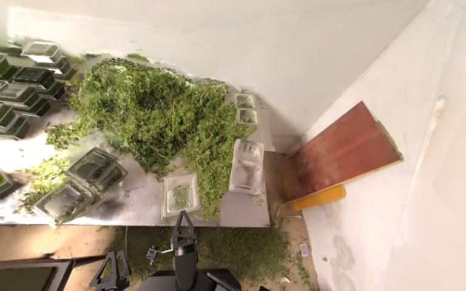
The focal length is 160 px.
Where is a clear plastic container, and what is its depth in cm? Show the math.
Location: (185, 200)
Edges: (178, 176), (182, 210)
Size in pixels = √((182 - 178)² + (210 - 176)²) = 34 px
Physical size ≈ 12.2 cm
Distance = focal length × physical size / size in pixels = 160 × 12.2 / 34 = 57.4 cm
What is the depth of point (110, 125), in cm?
74.6
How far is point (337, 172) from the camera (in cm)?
103.1
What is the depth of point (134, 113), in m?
0.703
